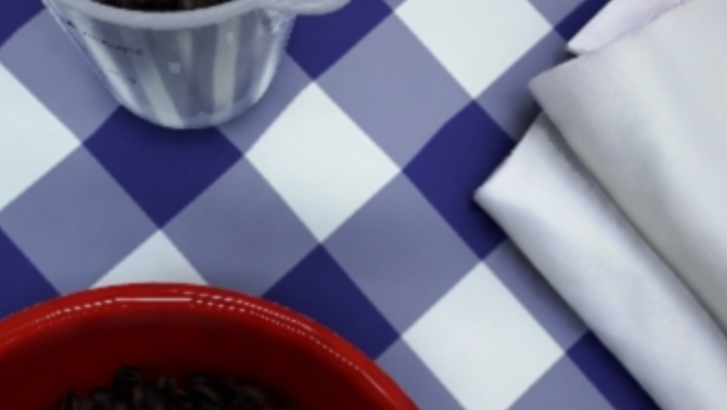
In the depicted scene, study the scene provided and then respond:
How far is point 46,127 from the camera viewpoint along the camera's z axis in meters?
0.18

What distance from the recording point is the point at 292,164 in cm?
19.9

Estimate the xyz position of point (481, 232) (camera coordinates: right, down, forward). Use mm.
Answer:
(40, 11, 210)

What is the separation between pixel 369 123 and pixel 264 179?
0.142 feet

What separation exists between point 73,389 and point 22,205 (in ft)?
0.23

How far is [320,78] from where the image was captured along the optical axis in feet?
0.68

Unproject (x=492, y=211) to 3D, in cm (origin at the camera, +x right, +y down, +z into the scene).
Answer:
(4.2, 0.3, 20.2)

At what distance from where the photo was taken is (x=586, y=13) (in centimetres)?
23.6

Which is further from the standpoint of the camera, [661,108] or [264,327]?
[661,108]

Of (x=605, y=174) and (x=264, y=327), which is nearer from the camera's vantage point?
(x=264, y=327)

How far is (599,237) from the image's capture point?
7.72 inches

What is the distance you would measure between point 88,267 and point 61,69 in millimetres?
72

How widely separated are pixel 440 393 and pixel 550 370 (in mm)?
40

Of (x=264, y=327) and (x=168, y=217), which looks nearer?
(x=264, y=327)

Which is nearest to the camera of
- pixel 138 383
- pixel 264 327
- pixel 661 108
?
pixel 264 327

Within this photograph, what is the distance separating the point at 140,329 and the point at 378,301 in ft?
0.28

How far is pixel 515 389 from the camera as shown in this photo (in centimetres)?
20.1

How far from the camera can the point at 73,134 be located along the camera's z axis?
0.18 metres

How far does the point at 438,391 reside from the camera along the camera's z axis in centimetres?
19.4

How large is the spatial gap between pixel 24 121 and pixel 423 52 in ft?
0.48

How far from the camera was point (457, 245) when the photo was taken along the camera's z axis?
207 millimetres

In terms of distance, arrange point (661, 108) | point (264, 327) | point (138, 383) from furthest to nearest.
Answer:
point (661, 108) → point (138, 383) → point (264, 327)

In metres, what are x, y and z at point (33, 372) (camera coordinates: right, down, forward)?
(-0.091, 0.045, 0.133)
